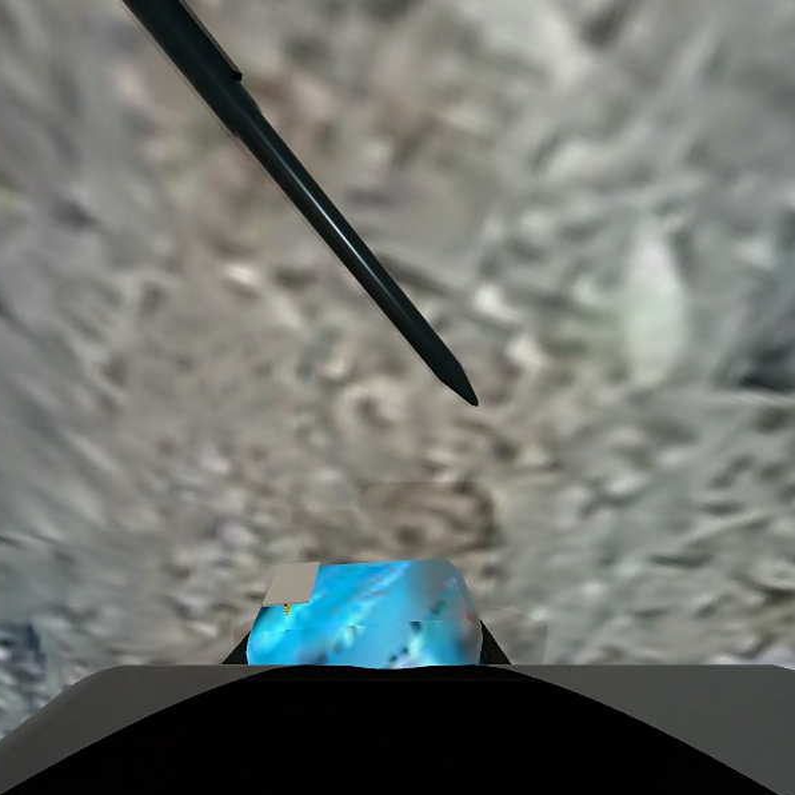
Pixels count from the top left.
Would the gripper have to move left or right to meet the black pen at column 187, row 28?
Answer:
left
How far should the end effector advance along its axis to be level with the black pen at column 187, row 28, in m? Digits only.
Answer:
0.023
